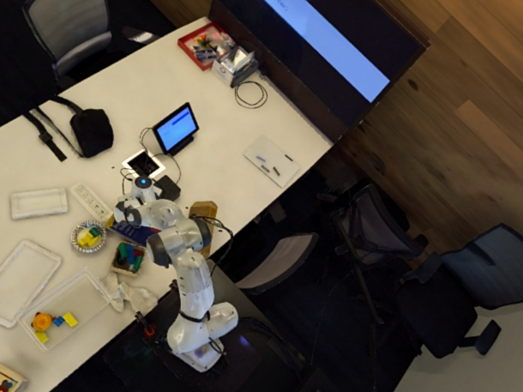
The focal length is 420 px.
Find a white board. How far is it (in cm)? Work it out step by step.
Pixel: (283, 162)
Endpoints: (252, 145), (290, 177)
Apparent size = √((290 - 252)² + (177 - 145)²) = 50 px
Real size ≈ 29.4 cm
Distance = focal length × real size / apparent size = 420 × 29.4 / 50 = 247.0 cm
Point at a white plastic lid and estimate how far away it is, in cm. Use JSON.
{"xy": [21, 284], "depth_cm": 181.7}
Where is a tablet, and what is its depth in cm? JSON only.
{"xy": [167, 129], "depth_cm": 218.1}
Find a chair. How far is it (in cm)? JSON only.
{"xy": [82, 8], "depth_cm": 237.8}
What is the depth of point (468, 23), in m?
2.00
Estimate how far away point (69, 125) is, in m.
2.17
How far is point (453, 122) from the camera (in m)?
2.37
